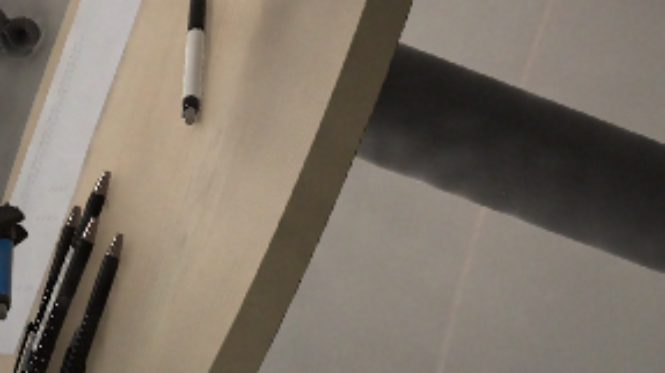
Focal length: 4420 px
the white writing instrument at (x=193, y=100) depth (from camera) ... 8.8 feet
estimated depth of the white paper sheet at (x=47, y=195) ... 9.9 feet
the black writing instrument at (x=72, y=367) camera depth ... 8.9 feet
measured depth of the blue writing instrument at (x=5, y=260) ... 8.9 feet
